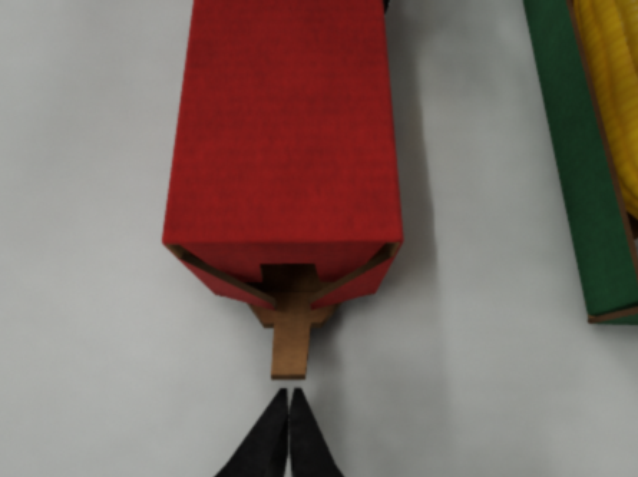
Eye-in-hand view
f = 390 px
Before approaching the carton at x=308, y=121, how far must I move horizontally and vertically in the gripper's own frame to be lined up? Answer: In gripper coordinates, pointing the fingers straight at the carton at x=308, y=121 calls for a shift of 0.6 centimetres to the right and 9.0 centimetres up.
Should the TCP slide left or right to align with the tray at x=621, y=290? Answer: The tray at x=621, y=290 is positioned to the gripper's right.
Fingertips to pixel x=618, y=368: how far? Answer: Pixel x=618, y=368 lies roughly 13.7 centimetres from the fingertips.
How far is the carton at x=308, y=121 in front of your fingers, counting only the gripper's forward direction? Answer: The gripper's remaining advance to be level with the carton at x=308, y=121 is 2.9 centimetres.
